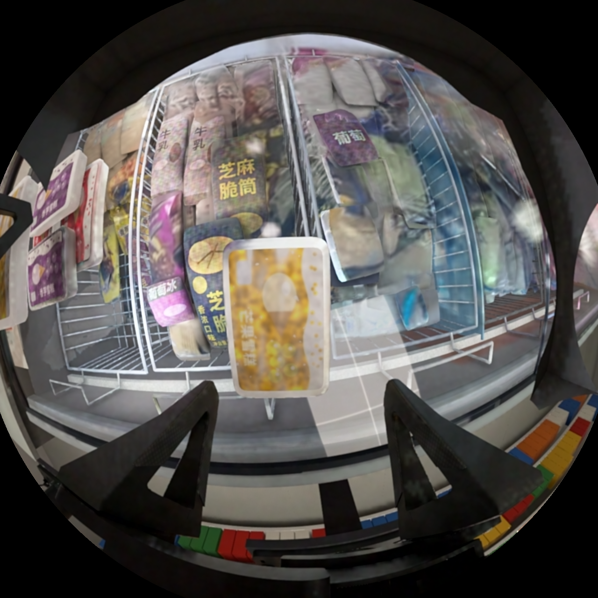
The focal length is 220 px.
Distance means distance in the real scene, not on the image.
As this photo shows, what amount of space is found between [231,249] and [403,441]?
130 millimetres

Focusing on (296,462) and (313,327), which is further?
(296,462)

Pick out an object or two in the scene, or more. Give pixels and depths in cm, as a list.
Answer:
- glass-topped case [246, 475]: 15.1 cm

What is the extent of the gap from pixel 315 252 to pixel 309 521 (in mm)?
1818

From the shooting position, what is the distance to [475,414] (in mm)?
157

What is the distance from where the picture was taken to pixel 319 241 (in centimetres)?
11.9

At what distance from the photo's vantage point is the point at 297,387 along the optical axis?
12.9 centimetres

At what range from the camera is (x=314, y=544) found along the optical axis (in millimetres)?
121

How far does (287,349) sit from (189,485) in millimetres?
91

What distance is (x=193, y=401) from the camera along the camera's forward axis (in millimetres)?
74

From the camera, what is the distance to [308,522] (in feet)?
3.236

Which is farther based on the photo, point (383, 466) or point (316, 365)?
point (383, 466)

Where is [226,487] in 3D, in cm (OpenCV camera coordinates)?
(-45.0, 116.9, 96.1)

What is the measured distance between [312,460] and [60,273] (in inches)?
10.34

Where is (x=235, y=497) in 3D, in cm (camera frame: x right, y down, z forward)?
(-40.6, 127.6, 96.5)

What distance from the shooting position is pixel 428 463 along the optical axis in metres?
0.992

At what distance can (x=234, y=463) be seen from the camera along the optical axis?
156 mm
